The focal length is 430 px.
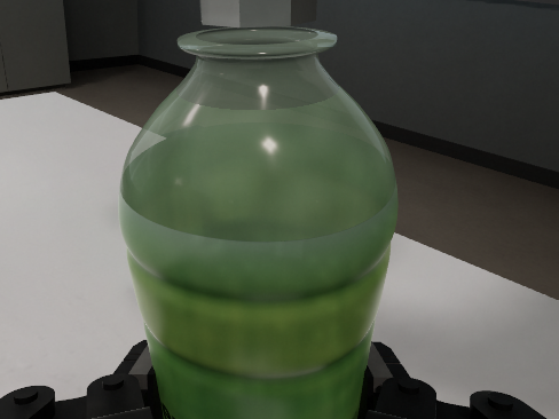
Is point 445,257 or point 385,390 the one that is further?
point 445,257

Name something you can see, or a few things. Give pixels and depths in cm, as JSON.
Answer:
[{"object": "green bottle", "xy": [229, 236], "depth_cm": 7.5}]

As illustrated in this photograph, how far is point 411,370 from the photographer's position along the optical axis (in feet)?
1.000

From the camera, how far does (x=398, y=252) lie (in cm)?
43.2

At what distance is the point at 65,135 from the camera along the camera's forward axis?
589 millimetres

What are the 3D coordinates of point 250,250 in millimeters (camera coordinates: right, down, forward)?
(-5, 7, 75)

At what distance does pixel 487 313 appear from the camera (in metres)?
0.369

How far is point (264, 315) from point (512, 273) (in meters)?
1.994

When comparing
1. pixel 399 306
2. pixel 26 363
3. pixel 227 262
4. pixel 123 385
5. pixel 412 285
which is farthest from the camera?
pixel 412 285

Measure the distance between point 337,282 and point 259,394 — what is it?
33mm

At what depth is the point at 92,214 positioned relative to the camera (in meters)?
0.421

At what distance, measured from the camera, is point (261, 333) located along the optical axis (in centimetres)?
8.4

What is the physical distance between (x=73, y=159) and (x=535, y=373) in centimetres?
51.5

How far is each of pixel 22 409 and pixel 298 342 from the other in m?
0.063

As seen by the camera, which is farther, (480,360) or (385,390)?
(480,360)

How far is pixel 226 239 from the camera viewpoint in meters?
0.075

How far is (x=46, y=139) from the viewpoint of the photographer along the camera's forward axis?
1.870 ft

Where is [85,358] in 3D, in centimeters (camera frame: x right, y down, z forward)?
(-12.5, 9.6, 27.4)
